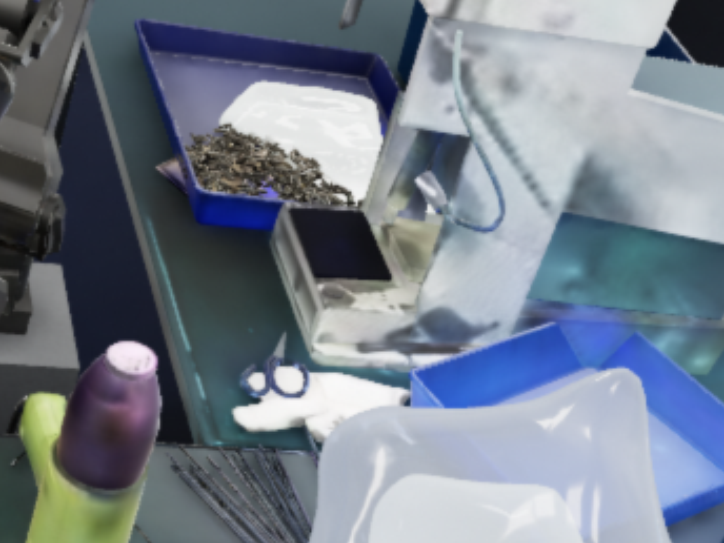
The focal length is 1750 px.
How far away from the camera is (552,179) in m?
1.464

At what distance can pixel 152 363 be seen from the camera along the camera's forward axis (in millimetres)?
1083

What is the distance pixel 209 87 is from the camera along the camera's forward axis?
6.014 feet

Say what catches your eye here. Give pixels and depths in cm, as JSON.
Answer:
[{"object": "white boxy machine", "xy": [611, 209], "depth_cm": 149.9}]

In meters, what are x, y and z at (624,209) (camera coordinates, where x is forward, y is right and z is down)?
(1.503, 0.222, -0.053)

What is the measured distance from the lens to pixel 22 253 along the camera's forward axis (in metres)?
1.377

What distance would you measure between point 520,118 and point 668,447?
33.8cm

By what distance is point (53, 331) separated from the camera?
4.714 ft

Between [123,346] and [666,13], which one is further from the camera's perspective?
[666,13]

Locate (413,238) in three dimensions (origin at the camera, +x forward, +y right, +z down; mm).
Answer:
(1582, 46, -29)

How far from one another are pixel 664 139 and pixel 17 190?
0.534 metres

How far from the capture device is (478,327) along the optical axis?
5.068 ft

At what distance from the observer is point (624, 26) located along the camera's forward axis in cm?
137.4

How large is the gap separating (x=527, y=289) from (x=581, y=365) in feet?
0.396

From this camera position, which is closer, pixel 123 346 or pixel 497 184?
pixel 123 346

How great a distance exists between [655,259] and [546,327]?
115 millimetres

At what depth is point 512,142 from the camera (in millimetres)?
1430
